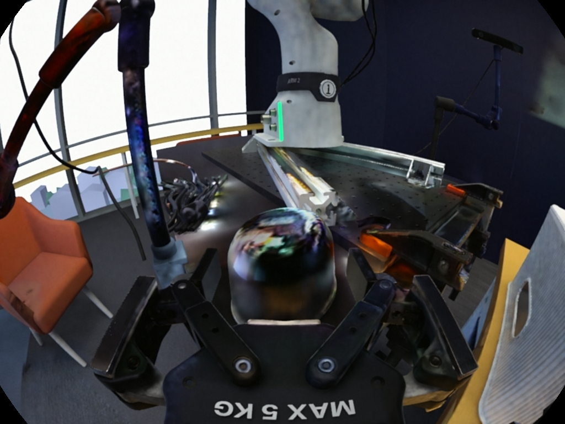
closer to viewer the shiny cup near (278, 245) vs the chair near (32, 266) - The shiny cup
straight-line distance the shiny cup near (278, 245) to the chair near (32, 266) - 146.4 cm
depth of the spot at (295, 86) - 36.1 cm
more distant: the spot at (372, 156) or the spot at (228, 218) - The spot at (372, 156)
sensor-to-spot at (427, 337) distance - 7.8 cm
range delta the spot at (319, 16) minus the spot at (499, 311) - 13.2 cm
